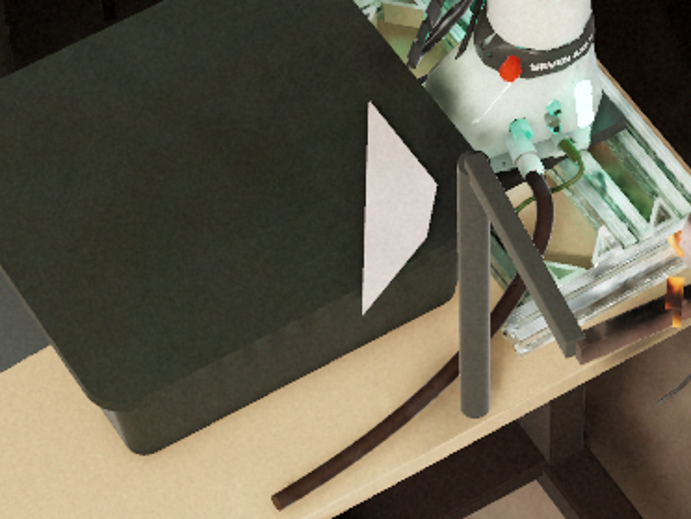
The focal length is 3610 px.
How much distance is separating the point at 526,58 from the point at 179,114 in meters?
0.37

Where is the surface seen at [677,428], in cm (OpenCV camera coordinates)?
(43.6, 22.2, 474.3)

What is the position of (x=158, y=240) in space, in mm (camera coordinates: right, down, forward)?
(-192, -19, 3704)

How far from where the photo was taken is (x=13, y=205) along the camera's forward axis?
3.74 meters

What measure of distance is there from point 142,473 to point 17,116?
40.0cm

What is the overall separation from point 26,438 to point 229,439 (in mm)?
213

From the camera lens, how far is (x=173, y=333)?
363.6 cm

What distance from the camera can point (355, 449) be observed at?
147.05 inches

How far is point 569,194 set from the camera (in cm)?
393.0

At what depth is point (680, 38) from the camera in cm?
494.7

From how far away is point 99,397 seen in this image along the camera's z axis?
11.789 feet

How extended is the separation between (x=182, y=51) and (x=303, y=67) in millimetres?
132

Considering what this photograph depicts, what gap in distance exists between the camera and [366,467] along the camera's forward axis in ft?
12.28

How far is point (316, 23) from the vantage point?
386.5 cm
